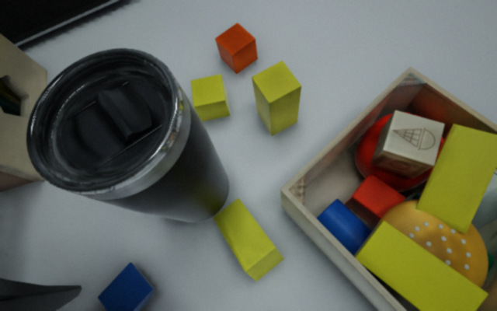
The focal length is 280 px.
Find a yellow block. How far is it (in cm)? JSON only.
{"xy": [392, 266], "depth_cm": 15.9}
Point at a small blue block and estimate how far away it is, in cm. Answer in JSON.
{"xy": [135, 288], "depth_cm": 21.4}
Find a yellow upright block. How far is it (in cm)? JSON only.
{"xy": [273, 109], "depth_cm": 21.7}
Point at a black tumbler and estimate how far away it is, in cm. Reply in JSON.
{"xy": [195, 164], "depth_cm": 14.3}
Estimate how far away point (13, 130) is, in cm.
25.6
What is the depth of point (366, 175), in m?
0.21
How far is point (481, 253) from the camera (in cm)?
16.6
